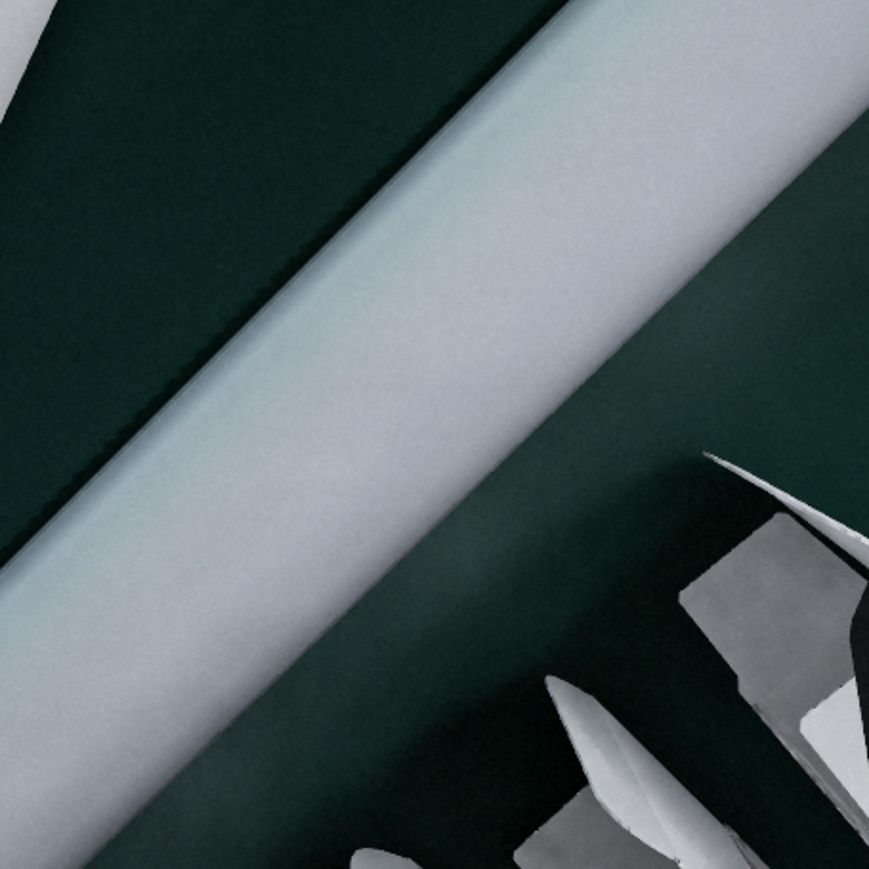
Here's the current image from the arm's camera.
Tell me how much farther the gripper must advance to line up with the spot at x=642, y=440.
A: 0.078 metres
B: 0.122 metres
A
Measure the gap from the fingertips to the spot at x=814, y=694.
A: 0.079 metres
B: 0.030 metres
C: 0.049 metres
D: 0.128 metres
D
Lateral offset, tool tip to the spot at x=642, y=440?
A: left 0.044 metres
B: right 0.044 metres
B
